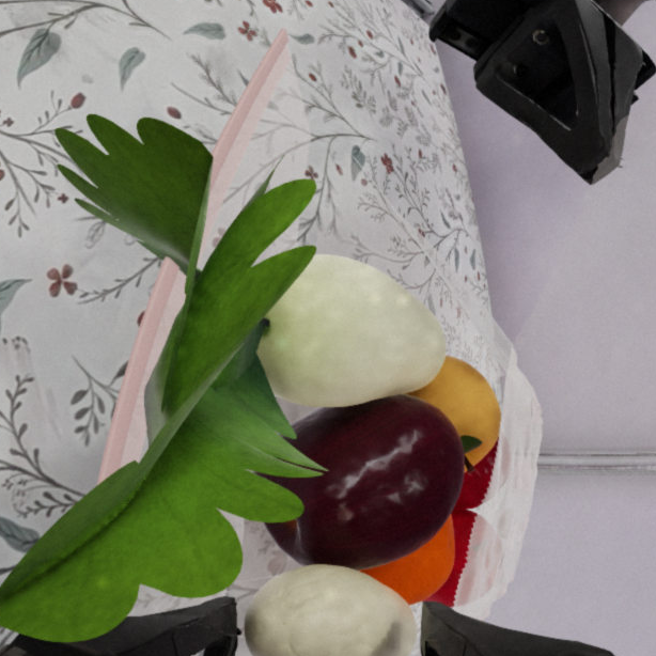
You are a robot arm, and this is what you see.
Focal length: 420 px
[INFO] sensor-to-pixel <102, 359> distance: 145mm
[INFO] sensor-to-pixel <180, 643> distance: 69mm
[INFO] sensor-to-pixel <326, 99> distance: 271mm
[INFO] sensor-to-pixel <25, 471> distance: 115mm
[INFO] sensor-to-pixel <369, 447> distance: 146mm
